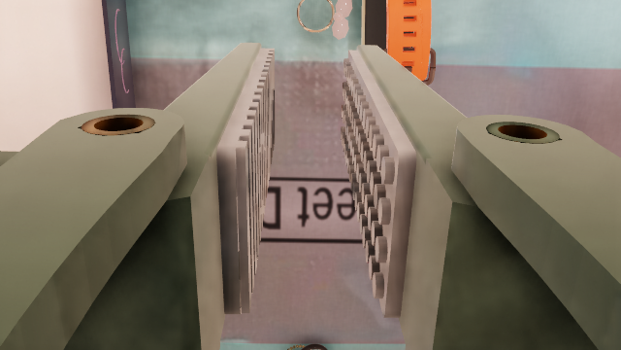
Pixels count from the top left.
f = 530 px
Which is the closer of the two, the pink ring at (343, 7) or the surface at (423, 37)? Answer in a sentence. Comparing the pink ring at (343, 7) with the surface at (423, 37), the nearer to the camera is the surface at (423, 37).
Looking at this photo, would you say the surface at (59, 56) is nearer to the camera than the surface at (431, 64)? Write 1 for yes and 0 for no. 0
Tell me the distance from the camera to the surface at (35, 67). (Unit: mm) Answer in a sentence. Measured from the camera, the surface at (35, 67) is 266 mm away.
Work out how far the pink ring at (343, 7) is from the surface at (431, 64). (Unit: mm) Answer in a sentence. In the real scene, the pink ring at (343, 7) and the surface at (431, 64) are separated by 65 mm, point to point.
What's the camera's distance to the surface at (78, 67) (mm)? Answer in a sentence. The estimated depth of the surface at (78, 67) from the camera is 266 mm.
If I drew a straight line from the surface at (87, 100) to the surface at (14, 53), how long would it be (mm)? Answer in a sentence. As the crow flies, the surface at (87, 100) to the surface at (14, 53) is 40 mm.
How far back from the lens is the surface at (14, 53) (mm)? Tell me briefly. The depth of the surface at (14, 53) is 263 mm.
